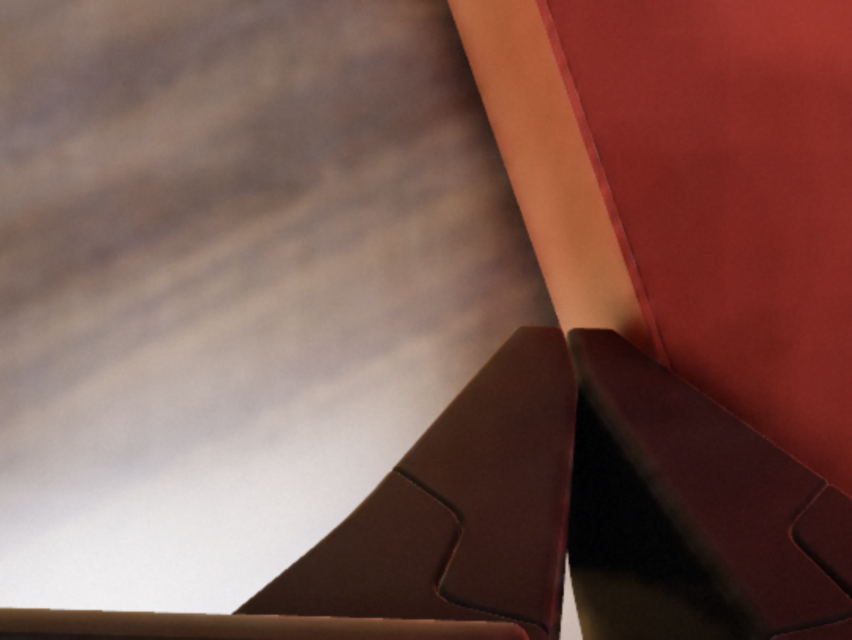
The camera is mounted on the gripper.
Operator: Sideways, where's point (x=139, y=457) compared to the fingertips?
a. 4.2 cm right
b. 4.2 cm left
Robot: b
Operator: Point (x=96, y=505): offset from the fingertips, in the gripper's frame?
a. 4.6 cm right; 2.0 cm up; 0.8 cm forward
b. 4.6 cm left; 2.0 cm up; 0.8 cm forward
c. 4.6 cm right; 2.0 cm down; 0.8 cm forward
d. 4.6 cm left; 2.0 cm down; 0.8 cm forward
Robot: d
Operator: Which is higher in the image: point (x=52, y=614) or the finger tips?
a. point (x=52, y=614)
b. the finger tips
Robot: b
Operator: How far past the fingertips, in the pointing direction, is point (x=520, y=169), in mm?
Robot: 18 mm
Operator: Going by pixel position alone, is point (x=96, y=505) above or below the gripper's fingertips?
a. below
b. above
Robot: a
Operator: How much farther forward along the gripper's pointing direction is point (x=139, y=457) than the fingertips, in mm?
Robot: 10 mm
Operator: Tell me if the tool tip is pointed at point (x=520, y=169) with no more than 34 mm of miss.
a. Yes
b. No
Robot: a
